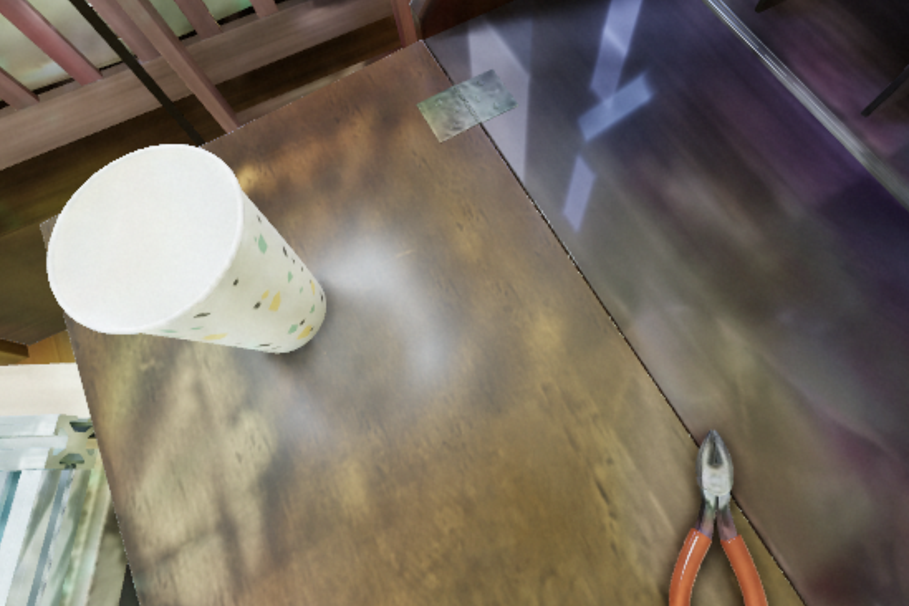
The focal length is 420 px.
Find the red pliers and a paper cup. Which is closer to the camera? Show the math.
Red pliers: at (686, 568), depth ≈ 22.6 cm
Paper cup: at (232, 282), depth ≈ 18.5 cm
Depths: 18.5 < 22.6
Answer: paper cup
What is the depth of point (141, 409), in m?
0.278
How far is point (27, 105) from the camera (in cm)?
67.4
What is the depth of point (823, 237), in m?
0.288
